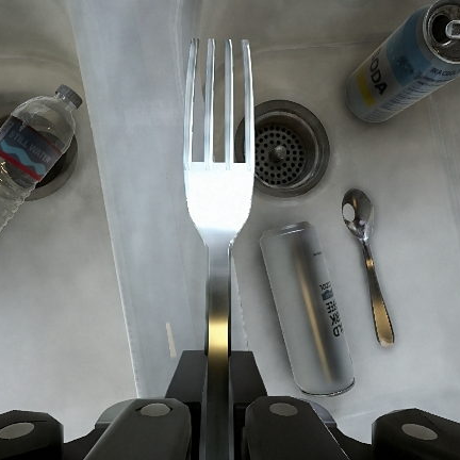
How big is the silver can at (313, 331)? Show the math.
True span ≈ 15.7 cm
Edges: (286, 225), (330, 397)
Apparent span = √((330 − 286)² + (397 − 225)²) = 178 px
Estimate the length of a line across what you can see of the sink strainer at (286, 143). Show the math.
True span ≈ 8.7 cm
Edges: (286, 112), (286, 189)
Apparent span = 189 − 112 = 77 px
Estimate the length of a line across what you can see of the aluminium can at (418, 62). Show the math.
True span ≈ 6.4 cm
Edges: (391, 34), (441, 87)
Apparent span = √((441 − 391)² + (87 − 34)²) = 73 px
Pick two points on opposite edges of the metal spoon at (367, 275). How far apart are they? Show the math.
True span ≈ 17.1 cm
Edges: (353, 188), (379, 343)
Apparent span = √((379 − 353)² + (343 − 188)²) = 157 px
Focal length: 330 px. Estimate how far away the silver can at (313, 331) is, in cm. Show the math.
Depth = focal length × true span / apparent span = 330 × 15.7 / 178 = 29.1 cm
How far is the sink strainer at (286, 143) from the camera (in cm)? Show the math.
Depth = focal length × true span / apparent span = 330 × 8.7 / 77 = 37.3 cm
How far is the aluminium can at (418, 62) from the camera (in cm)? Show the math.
Depth = focal length × true span / apparent span = 330 × 6.4 / 73 = 28.9 cm
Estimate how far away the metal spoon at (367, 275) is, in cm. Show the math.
Depth = focal length × true span / apparent span = 330 × 17.1 / 157 = 35.9 cm
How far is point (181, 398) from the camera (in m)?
0.06
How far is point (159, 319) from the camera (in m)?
0.15
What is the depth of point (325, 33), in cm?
35.9
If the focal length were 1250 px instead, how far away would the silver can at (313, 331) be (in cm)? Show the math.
Depth = focal length × true span / apparent span = 1250 × 15.7 / 178 = 110.3 cm
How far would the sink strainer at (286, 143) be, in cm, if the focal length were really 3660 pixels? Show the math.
Depth = focal length × true span / apparent span = 3660 × 8.7 / 77 = 413.5 cm
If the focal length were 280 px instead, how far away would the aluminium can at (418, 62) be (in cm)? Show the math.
Depth = focal length × true span / apparent span = 280 × 6.4 / 73 = 24.5 cm
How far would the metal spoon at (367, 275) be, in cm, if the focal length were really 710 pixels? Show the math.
Depth = focal length × true span / apparent span = 710 × 17.1 / 157 = 77.3 cm
